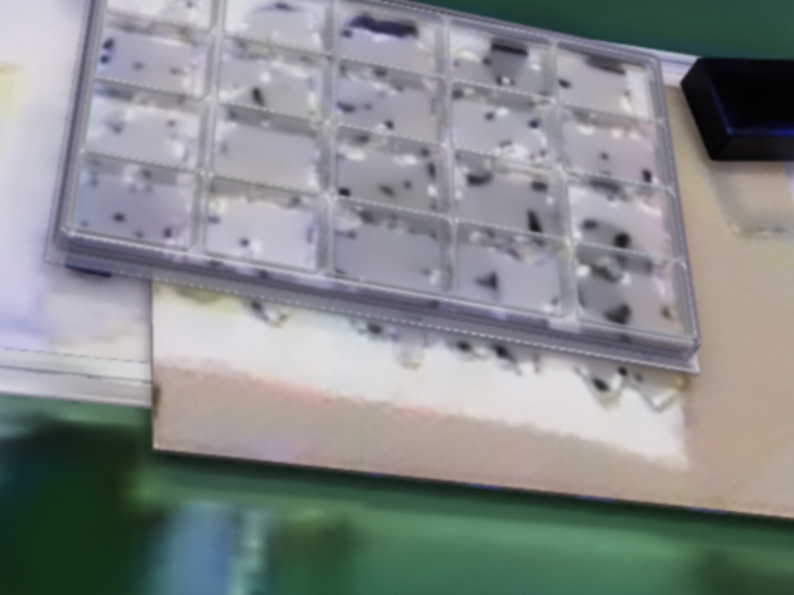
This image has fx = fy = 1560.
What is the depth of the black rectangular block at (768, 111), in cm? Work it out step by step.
True size ≈ 9.0 cm
Edges: (768, 59), (768, 161)
Apparent size = 161 - 59 = 102 px
Distance from the camera = focal length * true size / apparent size = 1560 * 9.0 / 102 = 137.6 cm
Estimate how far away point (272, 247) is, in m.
1.094
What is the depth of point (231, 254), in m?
1.082
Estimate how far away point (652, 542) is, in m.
1.061
